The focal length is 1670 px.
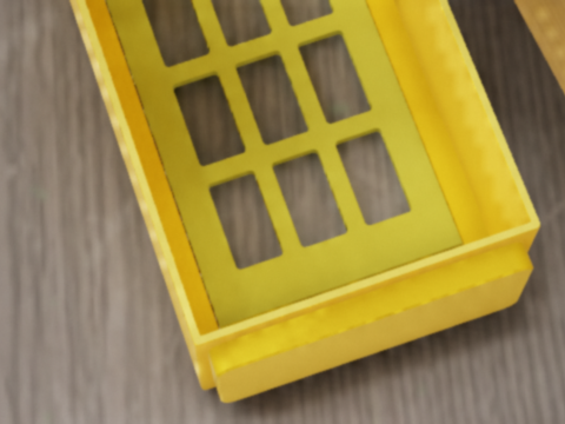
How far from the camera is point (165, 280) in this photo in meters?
0.318

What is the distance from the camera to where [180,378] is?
0.315 metres

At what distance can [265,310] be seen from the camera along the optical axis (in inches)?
12.46

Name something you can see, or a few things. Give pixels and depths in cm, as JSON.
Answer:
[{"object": "yellow toy block", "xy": [466, 180], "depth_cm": 32.5}]

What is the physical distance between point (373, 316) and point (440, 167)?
0.162 feet

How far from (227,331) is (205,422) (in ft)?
0.117

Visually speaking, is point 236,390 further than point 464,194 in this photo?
No

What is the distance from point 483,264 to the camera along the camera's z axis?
0.951ft

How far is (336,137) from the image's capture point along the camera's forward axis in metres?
0.327

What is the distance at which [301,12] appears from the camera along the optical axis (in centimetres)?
33.8

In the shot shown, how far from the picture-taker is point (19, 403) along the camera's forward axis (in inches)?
12.34

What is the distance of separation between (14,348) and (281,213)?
2.25 inches

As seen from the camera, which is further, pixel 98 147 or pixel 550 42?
pixel 98 147

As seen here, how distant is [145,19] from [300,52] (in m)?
0.032

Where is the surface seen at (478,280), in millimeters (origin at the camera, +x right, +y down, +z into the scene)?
(34, 12, 289)

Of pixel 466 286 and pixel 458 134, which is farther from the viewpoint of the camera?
pixel 458 134

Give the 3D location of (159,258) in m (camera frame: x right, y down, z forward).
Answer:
(-0.023, 0.009, 0.311)

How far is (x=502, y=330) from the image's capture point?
317mm
